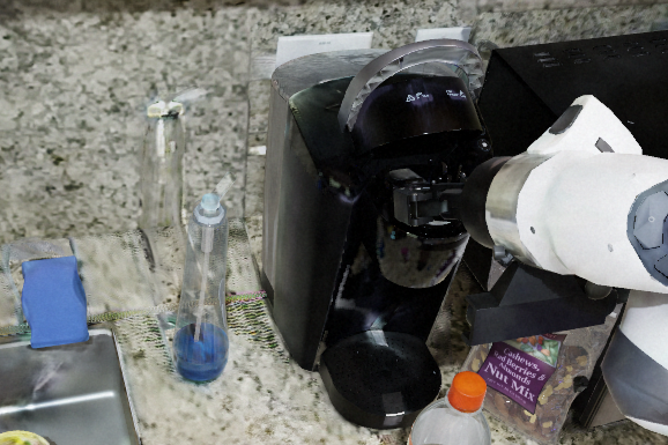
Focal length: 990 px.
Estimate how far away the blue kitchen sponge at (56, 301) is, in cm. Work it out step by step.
Physical size ~ 7.0 cm
Edges: (22, 306), (86, 297)
Size in the image = sqrt((86 - 22)**2 + (306 - 297)**2) = 65 px
Distance from the camera = focal length * physical size / size in the image = 990 * 7.0 / 65 = 106.6 cm
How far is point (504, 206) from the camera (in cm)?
70.6
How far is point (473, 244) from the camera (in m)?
1.207
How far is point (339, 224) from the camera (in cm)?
94.0
